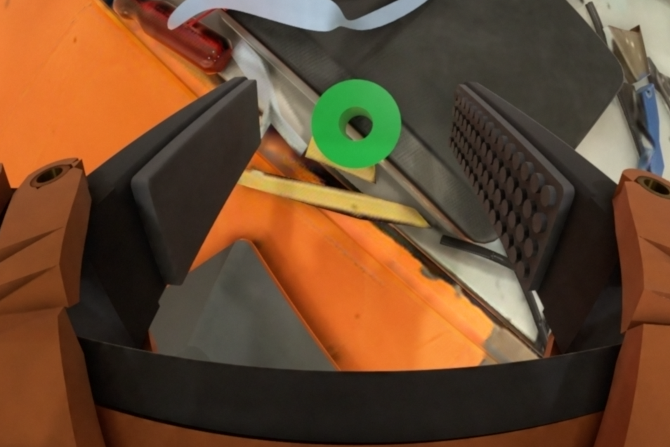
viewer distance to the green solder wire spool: 13.4 cm.
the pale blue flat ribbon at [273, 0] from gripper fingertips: 4.9 cm.
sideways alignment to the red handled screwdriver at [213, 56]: 8.0 cm to the left.
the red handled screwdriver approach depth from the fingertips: 9.0 cm.
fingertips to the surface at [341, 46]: 7.0 cm.
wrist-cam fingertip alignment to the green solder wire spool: 1.1 cm to the left, then 1.2 cm down.
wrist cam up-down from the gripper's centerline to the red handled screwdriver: 0.8 cm up.
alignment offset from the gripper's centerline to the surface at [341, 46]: 0.7 cm to the left, then 1.1 cm up.
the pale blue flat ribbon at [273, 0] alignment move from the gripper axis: 2.8 cm to the left, then 3.4 cm up.
